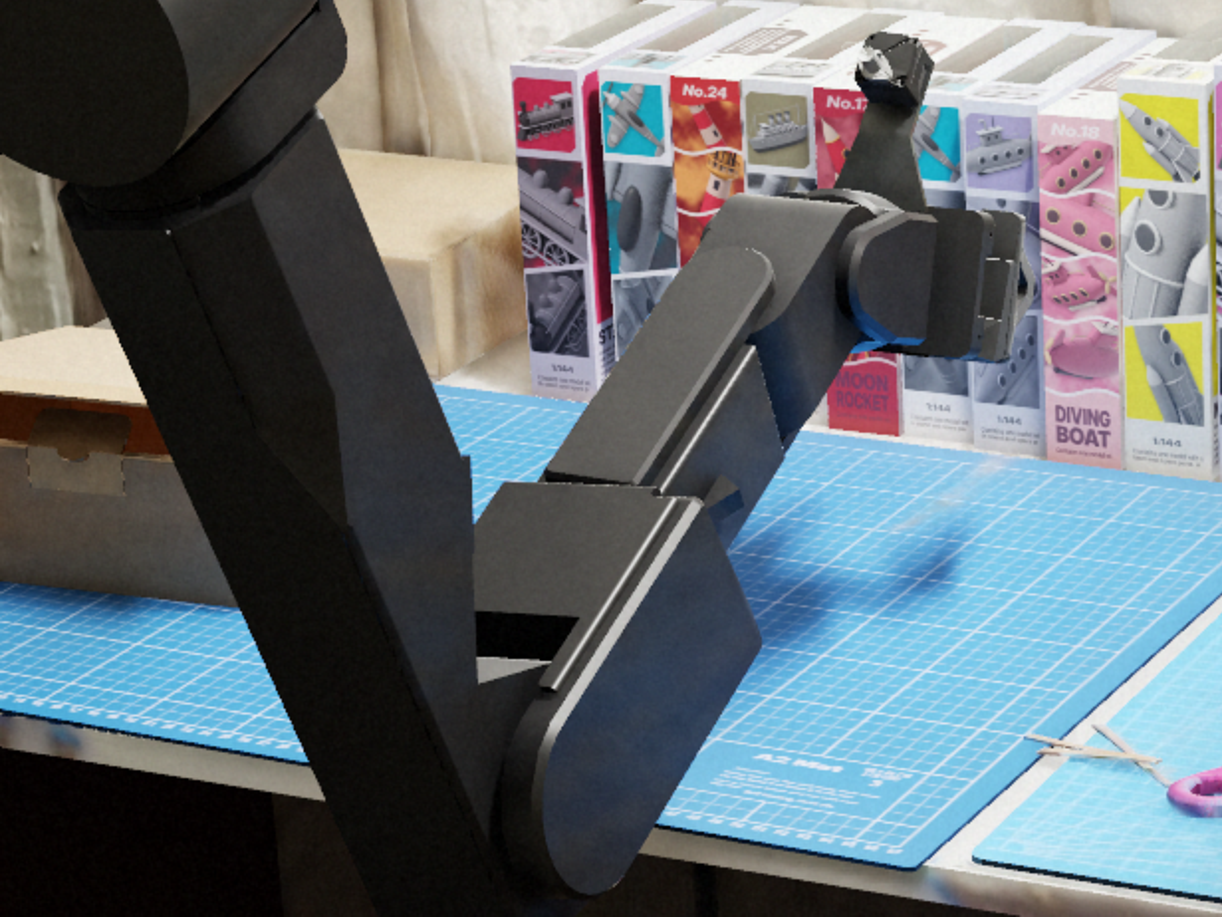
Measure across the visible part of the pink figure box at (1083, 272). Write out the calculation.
Actual size ≈ 19.4 cm
Edge pixels: (1062, 462), (1107, 69)
Size in the image = √((1107 - 1062)² + (462 - 69)²) = 396 px
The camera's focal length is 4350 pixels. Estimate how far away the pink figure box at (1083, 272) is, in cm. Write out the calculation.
Distance = focal length · actual size / size in the image = 4350 · 19.4 / 396 = 213.1 cm
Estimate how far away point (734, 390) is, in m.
1.757
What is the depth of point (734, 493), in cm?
174.5
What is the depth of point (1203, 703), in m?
1.843
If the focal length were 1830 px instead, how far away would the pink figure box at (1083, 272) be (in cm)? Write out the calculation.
Distance = focal length · actual size / size in the image = 1830 · 19.4 / 396 = 89.7 cm
